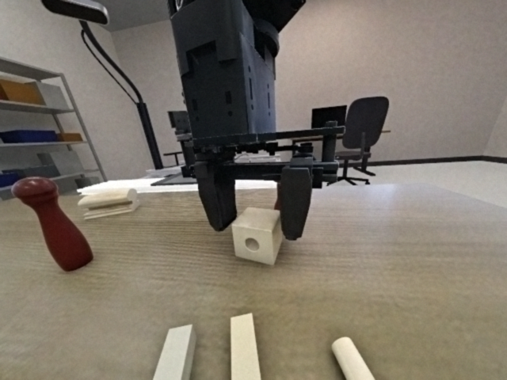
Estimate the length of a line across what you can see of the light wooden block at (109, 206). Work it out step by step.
Actual size ~ 3.2 cm
Edges: (107, 192), (111, 216)
Size in pixels = sqrt((111 - 107)**2 + (216 - 192)**2) = 24 px
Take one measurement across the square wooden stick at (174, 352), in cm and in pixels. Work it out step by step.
Actual size ~ 1.3 cm
Edges: (162, 350), (193, 355)
Size in pixels = sqrt((193 - 162)**2 + (355 - 350)**2) = 31 px
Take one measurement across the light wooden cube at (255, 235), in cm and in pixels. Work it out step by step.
Actual size ~ 3.9 cm
Edges: (253, 260), (259, 208)
Size in pixels = sqrt((259 - 253)**2 + (260 - 208)**2) = 52 px
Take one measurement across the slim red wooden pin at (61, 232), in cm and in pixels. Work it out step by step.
Actual size ~ 7.2 cm
Edges: (27, 177), (83, 266)
Size in pixels = sqrt((83 - 27)**2 + (266 - 177)**2) = 105 px
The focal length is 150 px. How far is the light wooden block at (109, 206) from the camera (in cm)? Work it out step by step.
Depth = focal length * actual size / size in pixels = 150 * 3.2 / 24 = 20.0 cm
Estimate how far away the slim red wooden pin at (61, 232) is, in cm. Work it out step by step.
Depth = focal length * actual size / size in pixels = 150 * 7.2 / 105 = 10.3 cm
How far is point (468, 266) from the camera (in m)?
0.093
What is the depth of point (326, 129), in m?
0.072
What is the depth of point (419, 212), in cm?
15.3
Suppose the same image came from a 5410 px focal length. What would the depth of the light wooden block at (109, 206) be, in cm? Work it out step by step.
Depth = focal length * actual size / size in pixels = 5410 * 3.2 / 24 = 721.3 cm
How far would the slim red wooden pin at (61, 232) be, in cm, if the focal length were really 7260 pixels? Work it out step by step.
Depth = focal length * actual size / size in pixels = 7260 * 7.2 / 105 = 497.8 cm
